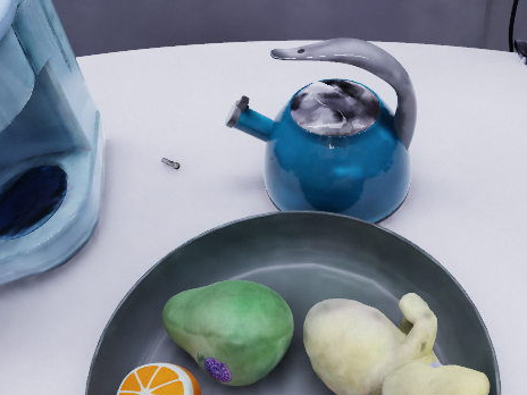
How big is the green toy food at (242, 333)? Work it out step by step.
Real size ≈ 6.6 cm
Opposite edges: (197, 288), (275, 366)
Size in the image = √((275 - 197)² + (366 - 288)²) = 110 px
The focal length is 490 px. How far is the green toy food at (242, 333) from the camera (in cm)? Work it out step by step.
Distance = focal length × real size / size in the image = 490 × 6.6 / 110 = 29.4 cm
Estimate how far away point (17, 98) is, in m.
0.28
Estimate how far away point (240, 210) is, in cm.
39.7
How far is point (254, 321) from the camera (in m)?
0.27
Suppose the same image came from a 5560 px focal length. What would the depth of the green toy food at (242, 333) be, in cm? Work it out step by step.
Distance = focal length × real size / size in the image = 5560 × 6.6 / 110 = 333.6 cm
